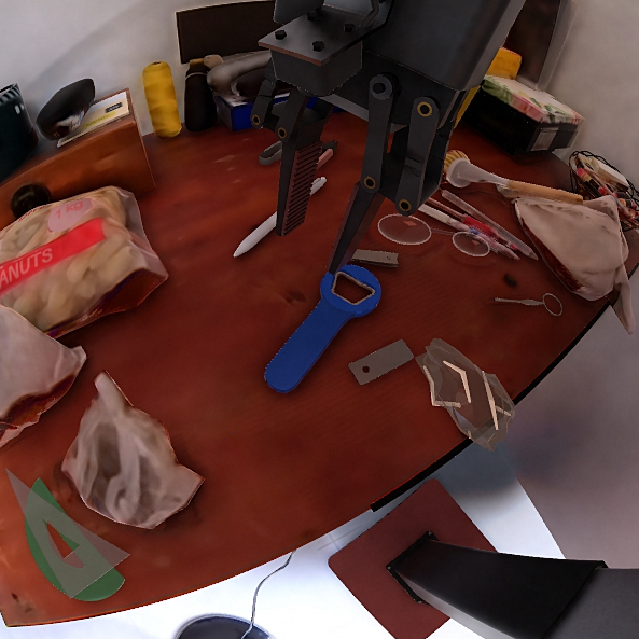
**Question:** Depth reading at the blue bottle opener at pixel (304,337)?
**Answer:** around 23.3cm

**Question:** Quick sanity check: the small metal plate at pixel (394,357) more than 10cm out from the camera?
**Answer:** yes

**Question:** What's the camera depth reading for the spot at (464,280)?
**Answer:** around 28.1cm

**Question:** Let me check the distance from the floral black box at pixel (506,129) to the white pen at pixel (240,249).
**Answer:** around 45.4cm

